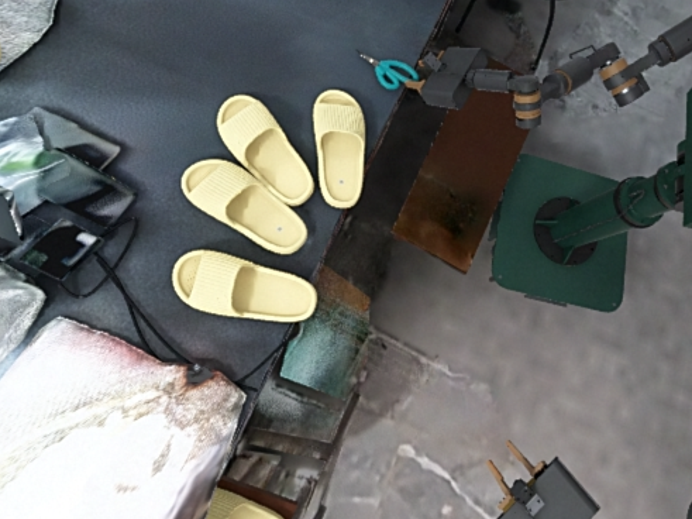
**Question:** What is the distance between point (455, 267) and point (100, 349), measured point to point? Use centimeters.
**Answer:** Around 83 cm.

**Question:** In terms of depth, which comes first from the camera: point (568, 282) or point (100, 349)?
**Answer:** Point (100, 349).

**Question:** Need to know if point (455, 267) is further from the camera than point (316, 375). Answer yes or no.
**Answer:** No.

**Question:** Say the depth of point (151, 368). Use centimeters.
**Answer:** Around 96 cm.

**Question:** Could you work out the distance between point (123, 452) and point (151, 368)? Use centimeters.
**Answer:** Around 12 cm.

**Question:** is the camera less than 40 cm away from point (34, 491)
Answer yes or no.
**Answer:** No.

